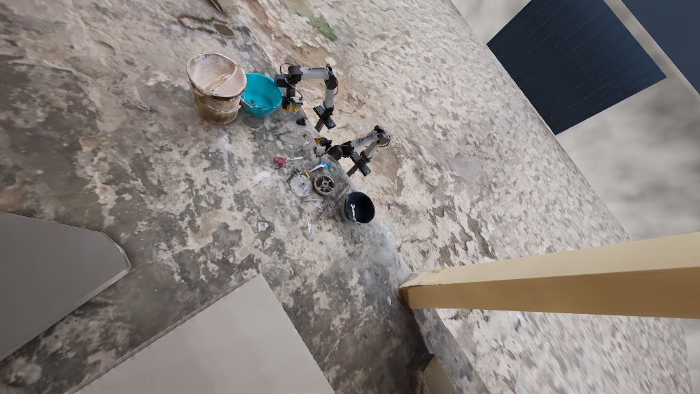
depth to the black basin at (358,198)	1.77 meters
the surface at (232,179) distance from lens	1.46 meters
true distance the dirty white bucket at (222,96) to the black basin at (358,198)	1.01 meters
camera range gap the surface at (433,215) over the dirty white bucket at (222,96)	1.66 meters
